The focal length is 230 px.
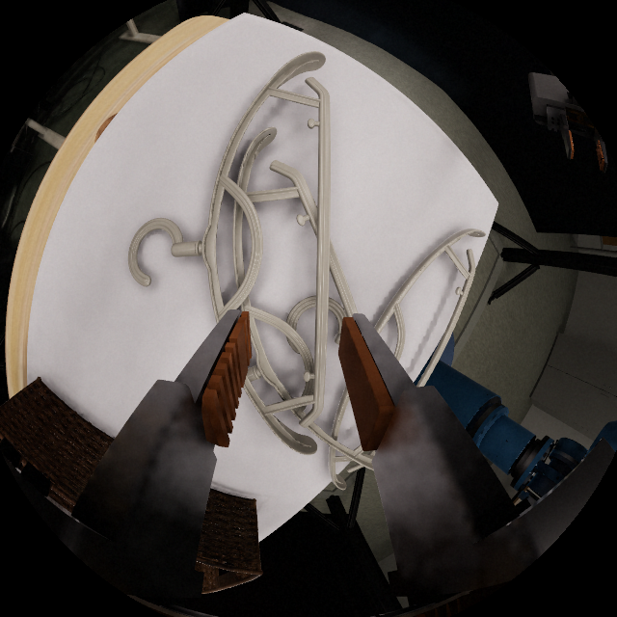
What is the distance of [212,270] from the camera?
18.0 centimetres

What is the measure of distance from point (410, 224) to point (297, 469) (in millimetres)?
349

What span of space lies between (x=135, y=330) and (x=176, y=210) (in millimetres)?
125

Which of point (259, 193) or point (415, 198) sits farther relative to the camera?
point (415, 198)

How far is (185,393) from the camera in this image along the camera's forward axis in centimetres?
3.1

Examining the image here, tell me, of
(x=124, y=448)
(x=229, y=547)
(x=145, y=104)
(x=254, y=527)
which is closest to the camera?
(x=124, y=448)

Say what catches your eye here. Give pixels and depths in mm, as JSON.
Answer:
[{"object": "plastic hanger", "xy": [316, 58], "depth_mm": 134}]

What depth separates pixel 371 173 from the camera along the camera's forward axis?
21.6 centimetres

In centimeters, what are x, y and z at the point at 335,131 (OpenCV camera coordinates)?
(2.9, -18.8, 19.8)

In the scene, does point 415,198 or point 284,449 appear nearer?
point 415,198

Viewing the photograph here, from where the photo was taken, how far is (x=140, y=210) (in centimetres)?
17.0

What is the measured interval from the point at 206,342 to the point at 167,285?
18.0 cm

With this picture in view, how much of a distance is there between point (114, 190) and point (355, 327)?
261 millimetres

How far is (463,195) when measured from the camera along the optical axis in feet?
0.818

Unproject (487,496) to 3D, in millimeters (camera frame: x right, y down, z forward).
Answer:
(21, 22, 15)

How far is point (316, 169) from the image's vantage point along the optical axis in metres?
0.203

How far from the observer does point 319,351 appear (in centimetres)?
19.6

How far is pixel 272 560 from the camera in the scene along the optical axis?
27.72 inches
